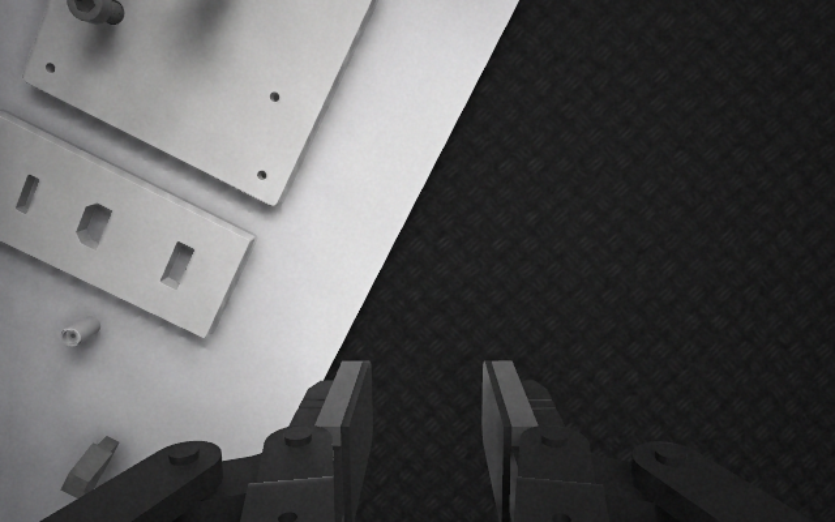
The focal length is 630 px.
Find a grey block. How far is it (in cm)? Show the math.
Pixel: (90, 470)
Edge pixels: (72, 495), (107, 435)
Size in pixels = √((107 − 72)² + (495 − 435)²) = 69 px
Physical size ≈ 2.9 cm
Depth = focal length × physical size ÷ size in pixels = 630 × 2.9 ÷ 69 = 26.5 cm
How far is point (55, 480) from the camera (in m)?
0.290
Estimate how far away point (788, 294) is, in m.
0.272
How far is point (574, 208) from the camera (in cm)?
26.6
